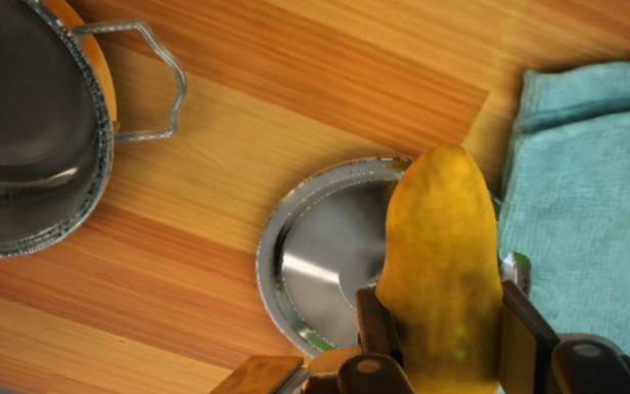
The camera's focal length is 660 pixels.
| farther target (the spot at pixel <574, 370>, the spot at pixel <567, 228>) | The spot at pixel <567, 228>. |
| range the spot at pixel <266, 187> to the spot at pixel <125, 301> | 7.9 cm. |
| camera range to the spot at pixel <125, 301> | 26.3 cm. |
